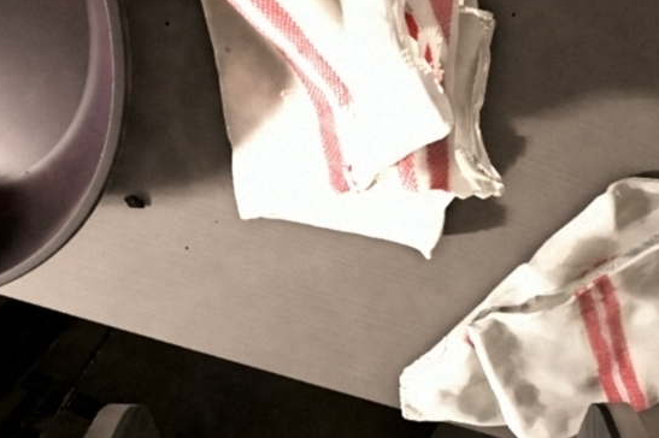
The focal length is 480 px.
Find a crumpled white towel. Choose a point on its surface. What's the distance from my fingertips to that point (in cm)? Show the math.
Where the fingertips would meet: at (370, 370), depth ≈ 10.8 cm
Crumpled white towel: at (347, 4), depth ≈ 19.5 cm
Ahead = object depth − fingertip depth = 19.5 − 10.8 = 8.7 cm
Right of the fingertips ≈ -1.2 cm
Down from the fingertips ≈ -11.6 cm
Total distance = √(ahead² + right² + down²) = √(8.7² + (-1.2)² + (-11.6)²) = 14.5 cm
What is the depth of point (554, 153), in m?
0.284
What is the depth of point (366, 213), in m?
0.292
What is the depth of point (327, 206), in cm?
29.1
